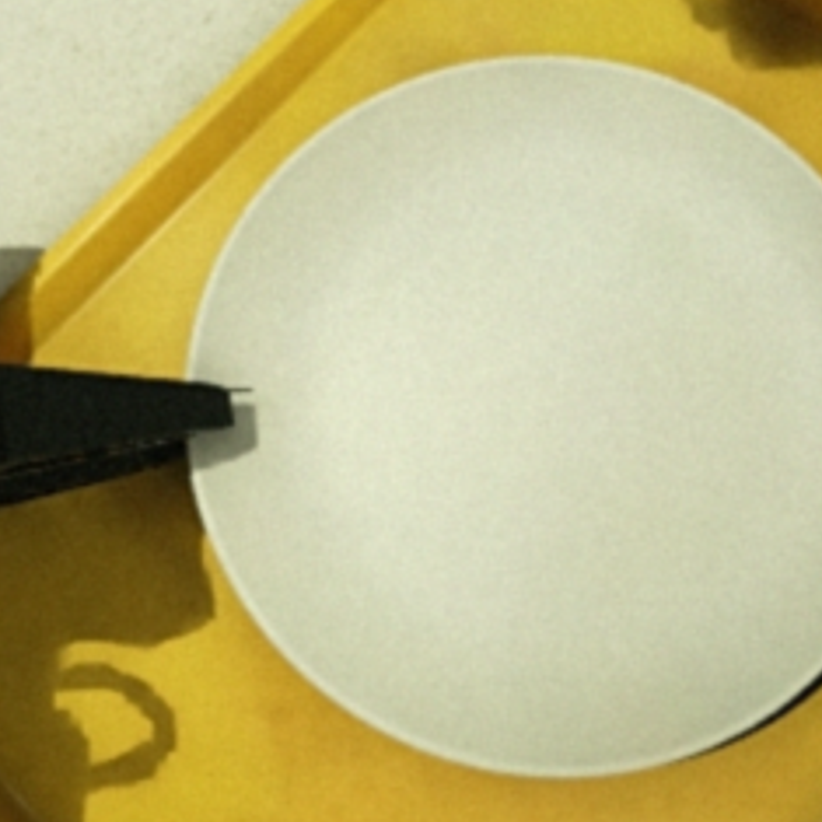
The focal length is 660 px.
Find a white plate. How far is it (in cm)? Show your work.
Location: (428, 505)
Edge pixels: (552, 56), (552, 776)
Apparent span = 776 - 56 = 720 px
True span ≈ 20.3 cm
Depth = focal length * true span / apparent span = 660 * 20.3 / 720 = 18.6 cm
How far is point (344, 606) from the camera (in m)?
0.174
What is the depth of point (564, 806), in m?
0.180
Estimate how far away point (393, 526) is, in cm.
18.5
